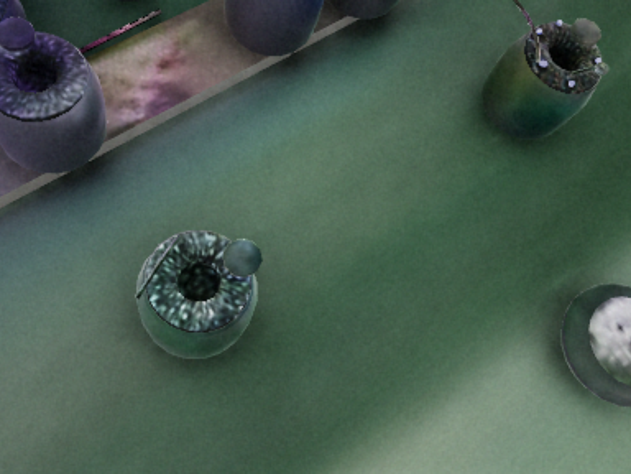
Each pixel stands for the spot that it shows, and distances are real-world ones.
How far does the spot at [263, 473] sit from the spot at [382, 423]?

59 mm

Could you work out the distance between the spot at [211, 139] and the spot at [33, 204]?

94 mm

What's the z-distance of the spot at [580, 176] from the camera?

365 mm

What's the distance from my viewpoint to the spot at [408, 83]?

363 mm

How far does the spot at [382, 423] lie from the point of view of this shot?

292 mm

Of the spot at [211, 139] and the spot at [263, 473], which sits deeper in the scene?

The spot at [211, 139]

